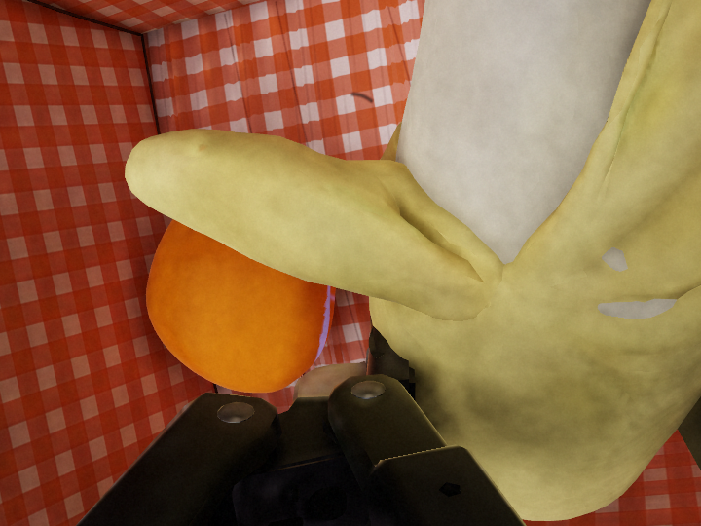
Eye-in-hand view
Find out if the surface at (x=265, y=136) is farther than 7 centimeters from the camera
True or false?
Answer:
true
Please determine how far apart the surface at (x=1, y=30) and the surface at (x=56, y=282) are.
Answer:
about 6.3 centimeters
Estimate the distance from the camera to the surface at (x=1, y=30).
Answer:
about 21.3 centimeters
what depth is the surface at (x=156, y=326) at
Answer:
about 22.1 centimeters
